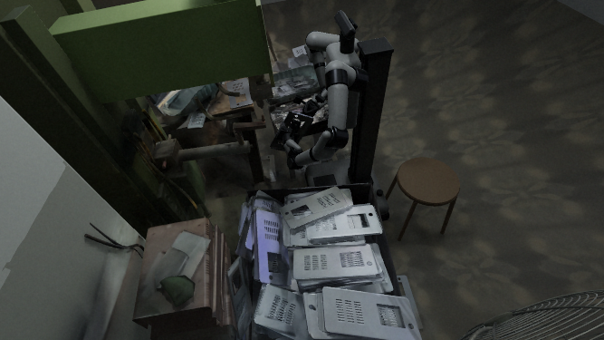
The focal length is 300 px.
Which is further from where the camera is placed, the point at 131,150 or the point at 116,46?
the point at 131,150

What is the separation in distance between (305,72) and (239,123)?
0.889 metres

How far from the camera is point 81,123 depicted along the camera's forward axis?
0.971m

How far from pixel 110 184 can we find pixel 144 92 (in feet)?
1.530

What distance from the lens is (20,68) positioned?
764 millimetres

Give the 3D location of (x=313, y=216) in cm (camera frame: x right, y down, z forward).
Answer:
(4.2, 17.7, 120.5)

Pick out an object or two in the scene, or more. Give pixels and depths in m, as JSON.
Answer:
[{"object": "stool", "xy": [424, 180], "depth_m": 1.792}, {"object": "vented panel", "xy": [330, 316], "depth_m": 0.917}]

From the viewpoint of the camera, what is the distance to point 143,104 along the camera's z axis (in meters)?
1.359

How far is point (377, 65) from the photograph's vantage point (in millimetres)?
1326

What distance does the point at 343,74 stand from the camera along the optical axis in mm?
1135

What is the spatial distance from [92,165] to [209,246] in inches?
24.36

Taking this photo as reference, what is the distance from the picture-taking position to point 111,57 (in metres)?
0.917

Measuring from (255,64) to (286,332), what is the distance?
89.4 cm

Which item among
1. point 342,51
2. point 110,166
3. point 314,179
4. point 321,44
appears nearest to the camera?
point 110,166

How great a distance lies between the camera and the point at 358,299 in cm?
98.1

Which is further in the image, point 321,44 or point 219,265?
point 321,44

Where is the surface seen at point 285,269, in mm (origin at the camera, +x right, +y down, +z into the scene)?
(-65, 365, 1139)

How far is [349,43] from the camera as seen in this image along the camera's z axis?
48.72 inches
